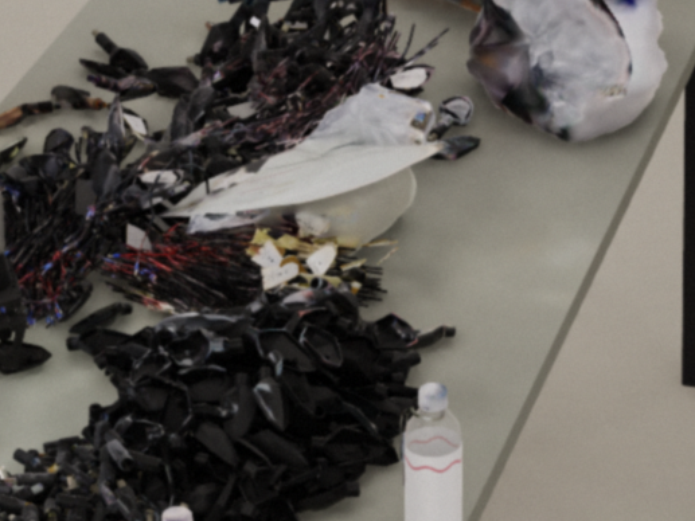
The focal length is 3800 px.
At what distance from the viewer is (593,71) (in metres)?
5.117

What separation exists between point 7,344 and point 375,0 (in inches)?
30.43

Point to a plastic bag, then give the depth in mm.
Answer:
[596, 75], 5112 mm

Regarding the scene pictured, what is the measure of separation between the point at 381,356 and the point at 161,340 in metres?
0.266

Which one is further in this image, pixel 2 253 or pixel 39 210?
pixel 39 210

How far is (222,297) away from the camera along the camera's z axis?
475.0cm

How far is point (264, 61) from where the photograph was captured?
5.126m

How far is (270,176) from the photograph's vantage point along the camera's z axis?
4.944 metres

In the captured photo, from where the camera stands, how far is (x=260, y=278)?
15.518 feet

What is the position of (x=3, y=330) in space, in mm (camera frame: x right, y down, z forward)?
(-416, 85, 4592)

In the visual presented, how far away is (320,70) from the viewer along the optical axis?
200.65 inches

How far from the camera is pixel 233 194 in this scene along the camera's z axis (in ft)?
16.088

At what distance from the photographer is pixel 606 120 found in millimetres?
5128

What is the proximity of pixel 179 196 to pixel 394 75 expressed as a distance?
1.102 ft

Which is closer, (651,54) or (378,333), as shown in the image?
(378,333)

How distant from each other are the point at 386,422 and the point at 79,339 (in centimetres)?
43.3

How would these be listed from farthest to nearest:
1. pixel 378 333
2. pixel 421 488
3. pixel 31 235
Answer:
pixel 31 235 > pixel 378 333 > pixel 421 488

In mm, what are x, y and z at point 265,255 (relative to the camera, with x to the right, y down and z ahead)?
(-103, -6, 4767)
